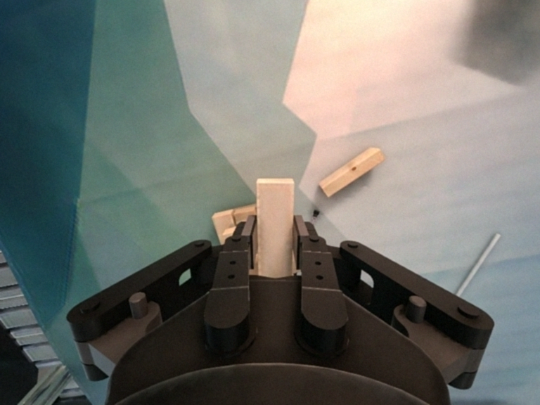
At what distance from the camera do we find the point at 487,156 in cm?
26.3

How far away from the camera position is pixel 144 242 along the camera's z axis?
0.32 meters

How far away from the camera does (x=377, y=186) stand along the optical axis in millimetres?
279

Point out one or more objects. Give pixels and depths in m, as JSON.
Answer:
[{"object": "wooden block", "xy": [271, 207], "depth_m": 0.145}]

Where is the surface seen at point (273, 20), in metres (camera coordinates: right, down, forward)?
(0.003, -0.190, 0.227)

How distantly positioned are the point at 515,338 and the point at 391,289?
0.47 metres

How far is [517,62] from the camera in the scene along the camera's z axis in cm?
23.2

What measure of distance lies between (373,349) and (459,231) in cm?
32.9

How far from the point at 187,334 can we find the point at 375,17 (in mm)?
308

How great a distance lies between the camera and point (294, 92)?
248 millimetres

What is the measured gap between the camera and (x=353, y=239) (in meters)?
0.30

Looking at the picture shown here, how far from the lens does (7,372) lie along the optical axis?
0.41m

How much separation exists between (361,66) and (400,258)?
25.4 cm

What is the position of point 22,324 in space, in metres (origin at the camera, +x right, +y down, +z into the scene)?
(-0.423, 0.209, 0.374)

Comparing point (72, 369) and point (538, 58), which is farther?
point (72, 369)

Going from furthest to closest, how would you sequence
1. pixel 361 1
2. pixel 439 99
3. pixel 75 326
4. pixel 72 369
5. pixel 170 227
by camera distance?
pixel 72 369 → pixel 170 227 → pixel 439 99 → pixel 361 1 → pixel 75 326

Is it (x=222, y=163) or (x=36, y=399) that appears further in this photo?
(x=36, y=399)

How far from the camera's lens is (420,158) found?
26.6cm
